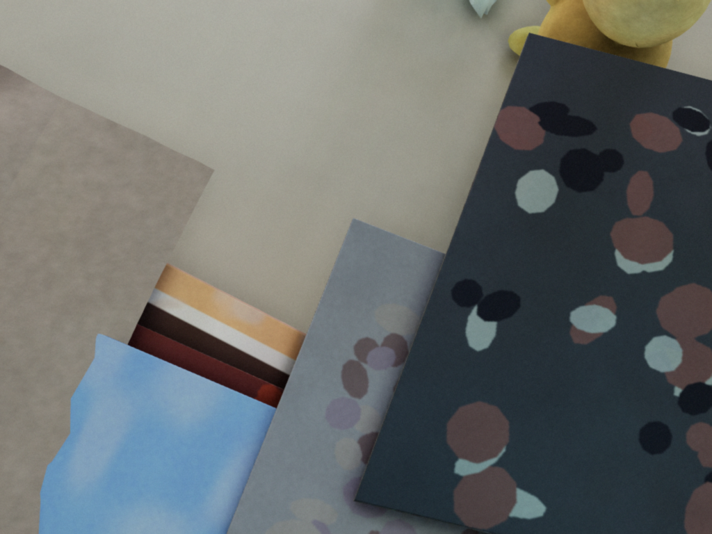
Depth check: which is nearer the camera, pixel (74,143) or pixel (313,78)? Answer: Pixel (74,143)
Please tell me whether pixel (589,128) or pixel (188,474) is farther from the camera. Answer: Pixel (589,128)
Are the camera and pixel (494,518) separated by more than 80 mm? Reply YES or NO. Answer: YES
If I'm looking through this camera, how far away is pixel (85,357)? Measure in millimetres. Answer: 197 mm
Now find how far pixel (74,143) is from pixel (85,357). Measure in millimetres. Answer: 57 mm
